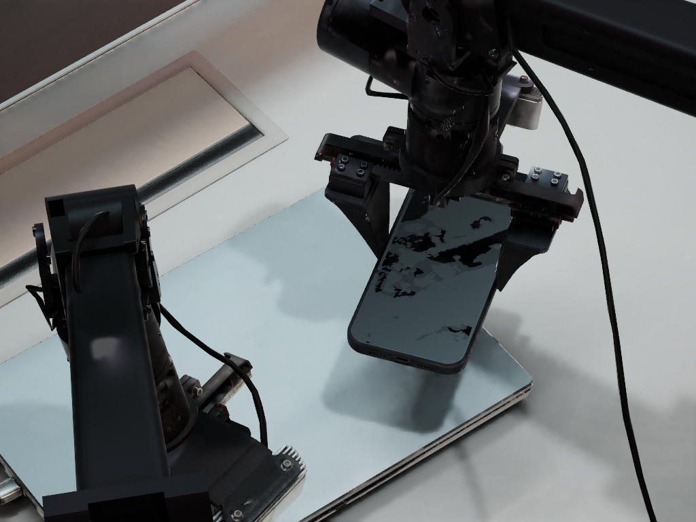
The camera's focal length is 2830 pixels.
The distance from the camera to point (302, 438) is 1.87 m.
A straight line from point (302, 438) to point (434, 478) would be 0.09 m long.
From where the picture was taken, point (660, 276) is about 1.98 m away.
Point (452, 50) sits 1.68 m from the camera.
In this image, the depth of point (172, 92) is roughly 2.11 m.
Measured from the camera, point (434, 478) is 1.88 m away.
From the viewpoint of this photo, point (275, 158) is 2.06 m away.
